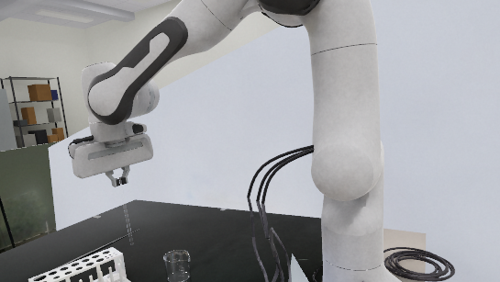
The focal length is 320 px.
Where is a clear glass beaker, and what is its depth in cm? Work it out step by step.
Position in the image: (175, 279)
Endpoints: (166, 274), (189, 271)
Apparent span = √((189 − 166)² + (274 − 271)²) = 23 px
Real span ≈ 6.2 cm
Depth = focal length × real span ÷ apparent span = 320 × 6.2 ÷ 23 = 86.3 cm
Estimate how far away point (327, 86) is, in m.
0.54
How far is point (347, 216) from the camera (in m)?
0.58
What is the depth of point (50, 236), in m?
1.34
